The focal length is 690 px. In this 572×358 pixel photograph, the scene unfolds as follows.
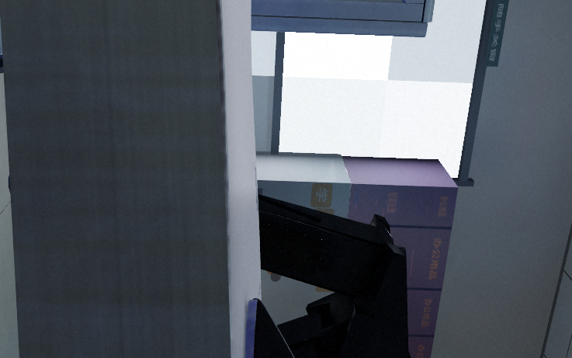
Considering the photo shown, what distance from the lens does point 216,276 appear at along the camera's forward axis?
0.057 m

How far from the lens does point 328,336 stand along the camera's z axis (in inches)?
20.84

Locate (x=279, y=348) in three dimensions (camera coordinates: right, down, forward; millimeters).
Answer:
(-1, 24, 97)

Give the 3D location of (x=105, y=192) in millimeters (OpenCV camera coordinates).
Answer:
(-15, 1, 56)

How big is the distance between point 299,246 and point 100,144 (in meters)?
0.459

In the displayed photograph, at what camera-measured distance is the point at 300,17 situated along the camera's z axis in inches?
27.99

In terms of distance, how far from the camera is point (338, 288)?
0.523 meters

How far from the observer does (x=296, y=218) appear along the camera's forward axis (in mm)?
517

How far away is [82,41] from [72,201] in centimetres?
1.3

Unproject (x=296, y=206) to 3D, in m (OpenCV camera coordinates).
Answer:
(0.008, 0.021, 0.542)

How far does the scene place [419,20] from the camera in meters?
0.714

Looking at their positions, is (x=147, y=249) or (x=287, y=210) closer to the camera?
(x=147, y=249)

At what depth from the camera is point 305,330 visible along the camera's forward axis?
1.806ft

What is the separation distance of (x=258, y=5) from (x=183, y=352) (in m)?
0.672

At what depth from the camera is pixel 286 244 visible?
20.10 inches

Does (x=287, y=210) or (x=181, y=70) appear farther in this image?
(x=287, y=210)

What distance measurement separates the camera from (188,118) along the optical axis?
2.22 inches

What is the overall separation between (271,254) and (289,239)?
18 millimetres

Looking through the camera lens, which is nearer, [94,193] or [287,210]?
[94,193]
